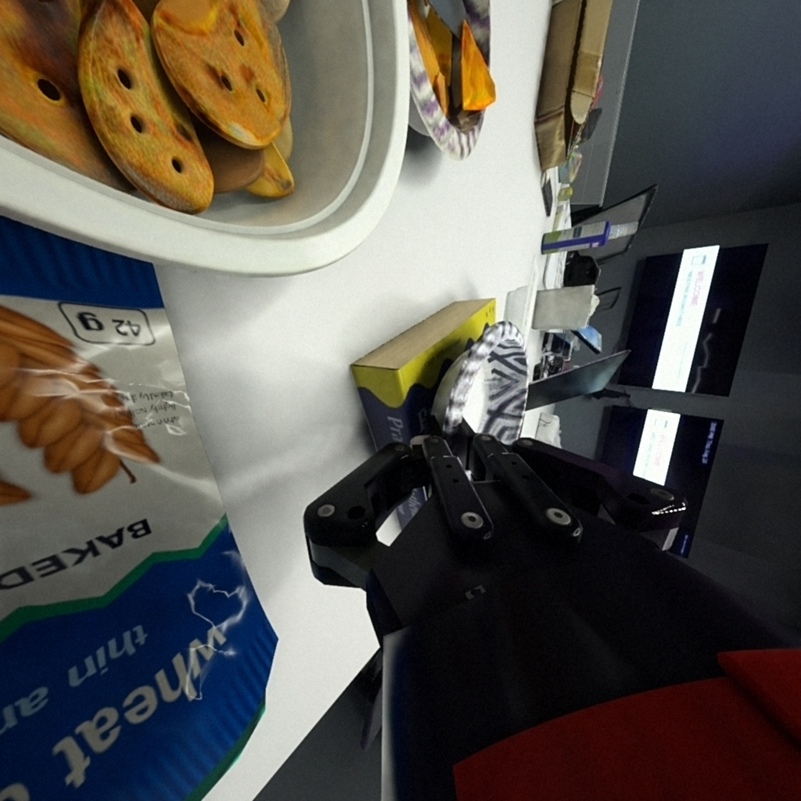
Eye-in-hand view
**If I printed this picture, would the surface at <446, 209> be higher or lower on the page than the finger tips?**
higher

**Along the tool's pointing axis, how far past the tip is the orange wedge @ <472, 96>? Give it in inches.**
approx. 3.3 inches

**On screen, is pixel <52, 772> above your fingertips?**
no

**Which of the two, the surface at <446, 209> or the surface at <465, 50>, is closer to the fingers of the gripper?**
the surface at <446, 209>

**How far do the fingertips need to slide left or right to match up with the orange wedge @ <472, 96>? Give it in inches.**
right by 1.1 inches

